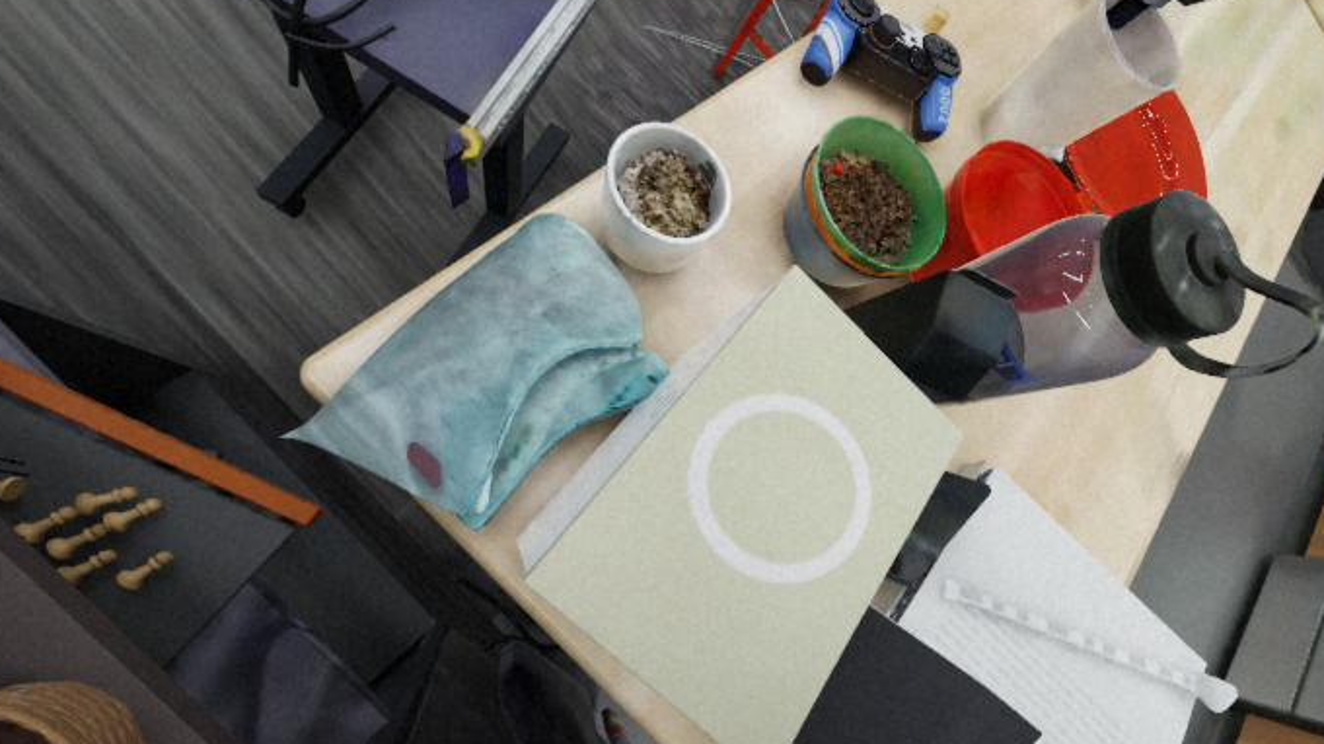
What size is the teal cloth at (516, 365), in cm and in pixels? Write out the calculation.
Actual size ≈ 17.8 cm
Opposite edges: (379, 475), (624, 279)
Apparent size = √((624 - 379)² + (475 - 279)²) = 314 px
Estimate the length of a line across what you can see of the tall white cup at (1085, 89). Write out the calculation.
Actual size ≈ 9.0 cm
Opposite edges: (1043, 45), (1113, 119)
Apparent size = √((1113 - 1043)² + (119 - 45)²) = 102 px
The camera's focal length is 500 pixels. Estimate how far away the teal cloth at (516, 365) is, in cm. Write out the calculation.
Distance from the camera = focal length × actual size / apparent size = 500 × 17.8 / 314 = 28.3 cm
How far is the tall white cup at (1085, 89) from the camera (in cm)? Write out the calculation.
Distance from the camera = focal length × actual size / apparent size = 500 × 9.0 / 102 = 44.1 cm
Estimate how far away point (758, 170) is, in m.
0.404
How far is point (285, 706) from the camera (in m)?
0.615
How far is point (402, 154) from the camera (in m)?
1.290
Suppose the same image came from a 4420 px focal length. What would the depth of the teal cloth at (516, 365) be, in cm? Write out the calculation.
Distance from the camera = focal length × actual size / apparent size = 4420 × 17.8 / 314 = 250.6 cm
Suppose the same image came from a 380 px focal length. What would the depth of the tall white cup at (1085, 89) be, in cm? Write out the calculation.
Distance from the camera = focal length × actual size / apparent size = 380 × 9.0 / 102 = 33.5 cm
